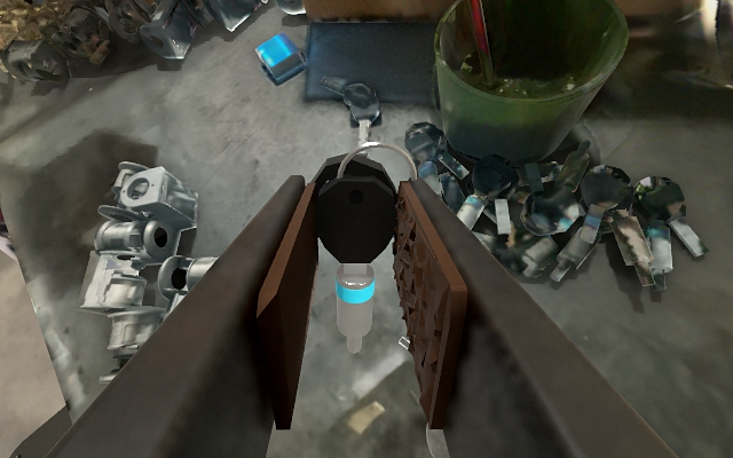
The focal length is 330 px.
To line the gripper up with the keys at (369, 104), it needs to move 0.012 m to the right.
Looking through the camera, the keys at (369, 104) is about 0.241 m away.
